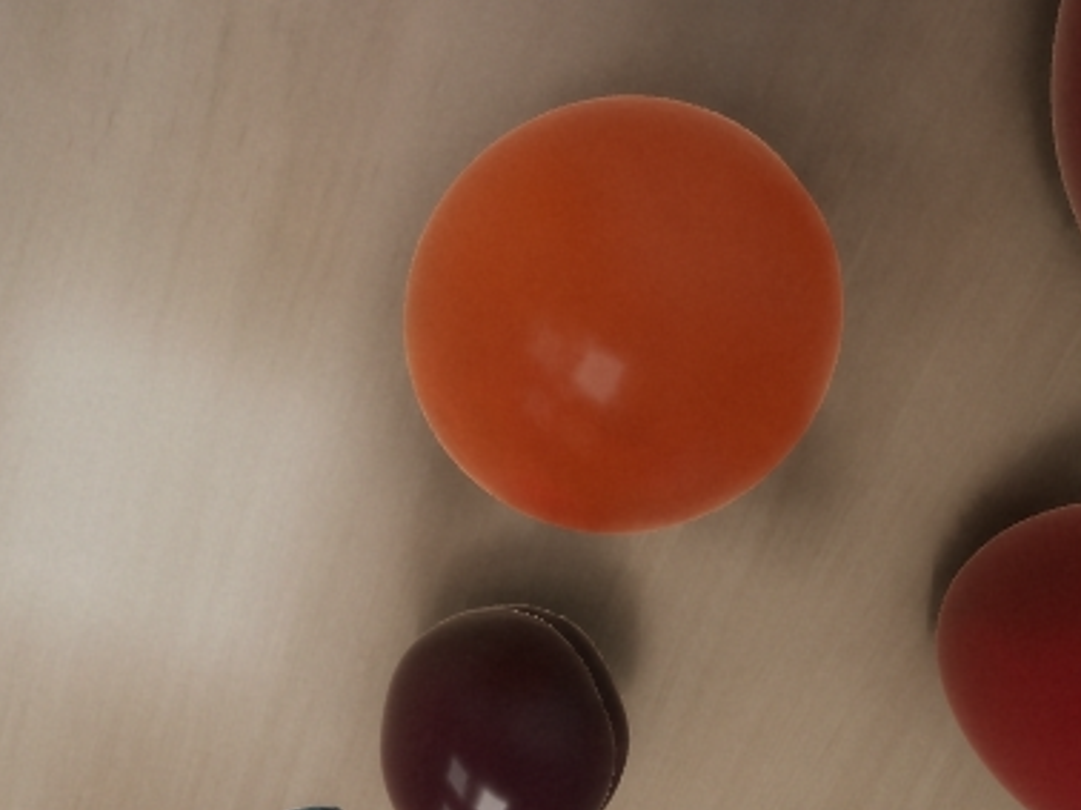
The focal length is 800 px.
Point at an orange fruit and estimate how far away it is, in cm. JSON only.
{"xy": [550, 273], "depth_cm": 10.7}
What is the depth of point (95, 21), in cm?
15.5
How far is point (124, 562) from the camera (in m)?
0.186
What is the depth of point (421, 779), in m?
0.151
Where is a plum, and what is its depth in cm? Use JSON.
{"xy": [456, 731], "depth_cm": 14.8}
